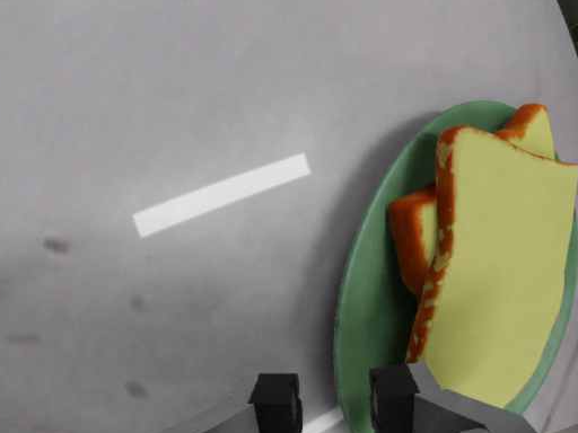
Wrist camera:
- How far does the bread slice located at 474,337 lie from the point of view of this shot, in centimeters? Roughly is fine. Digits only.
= 10
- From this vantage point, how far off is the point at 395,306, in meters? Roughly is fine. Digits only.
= 0.12
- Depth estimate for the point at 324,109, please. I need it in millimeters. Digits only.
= 118
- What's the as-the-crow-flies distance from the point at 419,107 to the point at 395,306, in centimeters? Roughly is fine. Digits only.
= 8
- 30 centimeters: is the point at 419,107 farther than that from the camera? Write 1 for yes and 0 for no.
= 0
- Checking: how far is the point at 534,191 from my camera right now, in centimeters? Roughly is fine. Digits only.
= 11
